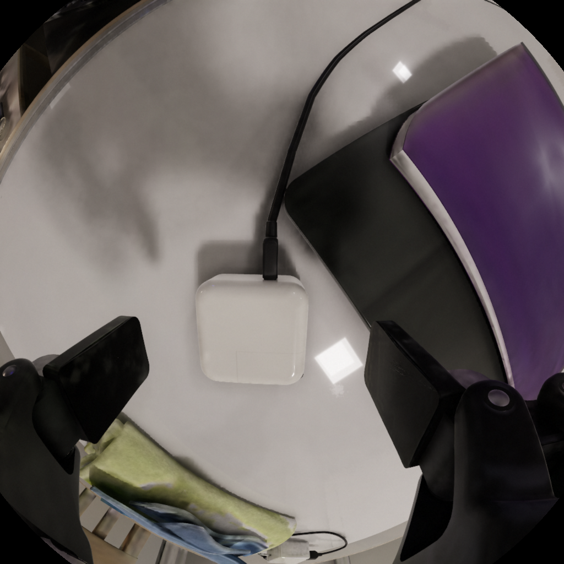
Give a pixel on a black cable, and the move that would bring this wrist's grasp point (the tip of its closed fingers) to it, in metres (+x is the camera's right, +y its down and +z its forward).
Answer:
(327,70), offset (0.034, -0.128, 0.013)

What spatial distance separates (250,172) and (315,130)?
0.038 m

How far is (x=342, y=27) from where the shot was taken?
0.084 metres

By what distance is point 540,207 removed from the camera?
7.6cm

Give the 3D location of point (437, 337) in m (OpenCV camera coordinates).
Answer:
(0.081, 0.029, 0.107)

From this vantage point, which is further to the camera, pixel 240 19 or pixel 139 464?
pixel 139 464

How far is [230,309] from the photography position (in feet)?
0.294

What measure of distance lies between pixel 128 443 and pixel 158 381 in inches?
2.43

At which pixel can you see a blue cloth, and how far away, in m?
(174,530), 0.097 m

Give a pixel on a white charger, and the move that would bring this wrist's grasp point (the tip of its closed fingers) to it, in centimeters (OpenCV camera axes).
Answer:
(253, 342), offset (-0.1, 0.5, 1.5)

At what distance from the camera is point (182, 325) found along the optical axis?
4.72 inches

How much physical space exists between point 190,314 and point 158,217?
2.05 inches

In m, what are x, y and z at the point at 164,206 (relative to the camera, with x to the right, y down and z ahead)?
(-0.058, -0.038, 0.107)

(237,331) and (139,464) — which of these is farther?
(139,464)

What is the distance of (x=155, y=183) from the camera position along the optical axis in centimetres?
10.4

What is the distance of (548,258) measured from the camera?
0.083 metres

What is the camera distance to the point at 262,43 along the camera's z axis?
88mm

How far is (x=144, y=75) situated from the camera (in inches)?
3.49

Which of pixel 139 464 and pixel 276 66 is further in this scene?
pixel 139 464

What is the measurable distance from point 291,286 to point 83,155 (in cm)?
14.6
